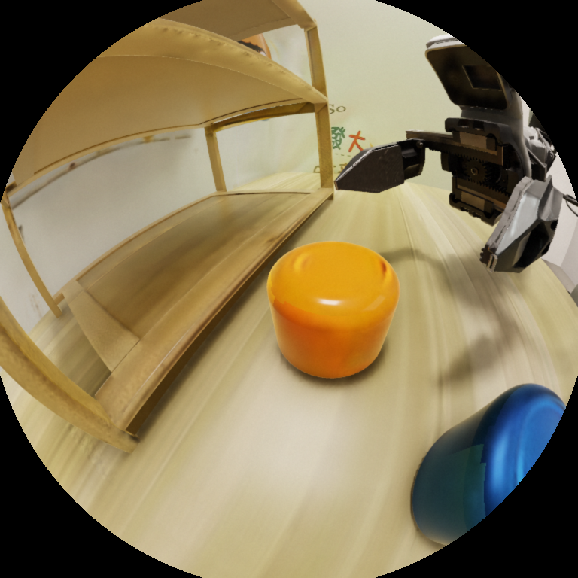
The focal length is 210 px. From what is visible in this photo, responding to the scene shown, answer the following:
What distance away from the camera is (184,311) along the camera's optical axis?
91 mm

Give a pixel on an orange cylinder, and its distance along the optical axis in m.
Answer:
(334, 350), 0.065 m

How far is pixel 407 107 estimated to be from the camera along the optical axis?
34.9 cm

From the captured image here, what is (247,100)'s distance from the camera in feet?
0.546

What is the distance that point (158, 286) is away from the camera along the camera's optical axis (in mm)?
115

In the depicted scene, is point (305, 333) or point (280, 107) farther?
point (280, 107)

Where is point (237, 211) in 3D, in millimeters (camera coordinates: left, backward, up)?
(59, -222, 89)

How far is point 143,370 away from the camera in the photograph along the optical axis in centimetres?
6.5

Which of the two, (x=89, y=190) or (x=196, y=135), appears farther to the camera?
(x=196, y=135)

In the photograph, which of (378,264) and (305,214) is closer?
(378,264)

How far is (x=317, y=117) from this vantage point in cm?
21.3

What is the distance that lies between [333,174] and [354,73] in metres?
0.469

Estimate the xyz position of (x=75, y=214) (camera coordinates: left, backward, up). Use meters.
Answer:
(0.281, -0.156, 0.099)

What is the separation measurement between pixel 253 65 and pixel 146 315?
0.552 ft

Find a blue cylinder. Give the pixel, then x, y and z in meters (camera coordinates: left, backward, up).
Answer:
(453, 454), at (-0.043, -0.030, -0.043)

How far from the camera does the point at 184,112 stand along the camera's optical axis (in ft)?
0.504

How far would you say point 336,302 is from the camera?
5.9cm

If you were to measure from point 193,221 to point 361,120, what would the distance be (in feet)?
1.840

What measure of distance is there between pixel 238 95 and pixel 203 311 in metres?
0.214
